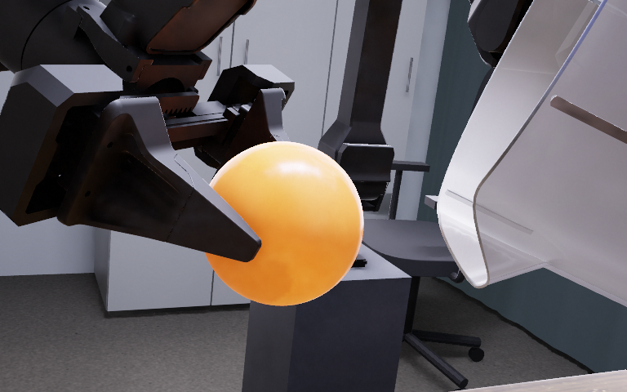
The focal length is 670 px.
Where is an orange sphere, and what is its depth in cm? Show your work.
Location: (292, 230)
Edges: (280, 305), (290, 142)
Apparent size = √((290 − 280)² + (305 − 142)²) = 163 px
True size ≈ 7.1 cm
Distance from the camera = focal length × true size / apparent size = 670 × 7.1 / 163 = 29.2 cm
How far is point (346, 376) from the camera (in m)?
0.768
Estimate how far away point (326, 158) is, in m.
0.299
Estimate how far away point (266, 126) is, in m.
0.353
